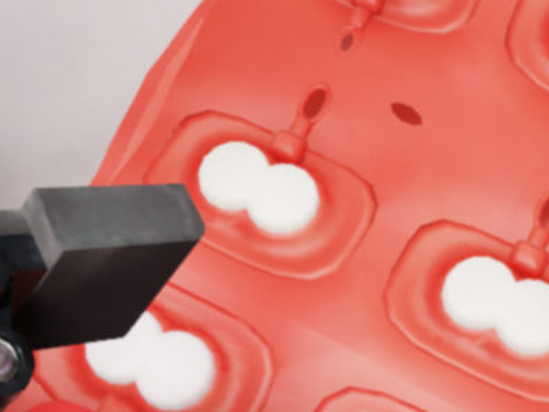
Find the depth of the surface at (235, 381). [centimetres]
Approximately 24 centimetres.
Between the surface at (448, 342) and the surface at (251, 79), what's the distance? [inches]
Just about 3 inches.
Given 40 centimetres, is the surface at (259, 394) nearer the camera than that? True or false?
True
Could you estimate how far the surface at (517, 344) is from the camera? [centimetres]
Approximately 23 centimetres.
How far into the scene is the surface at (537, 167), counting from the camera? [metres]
That's 0.25 metres.
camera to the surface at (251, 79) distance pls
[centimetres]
Close to 27 centimetres.
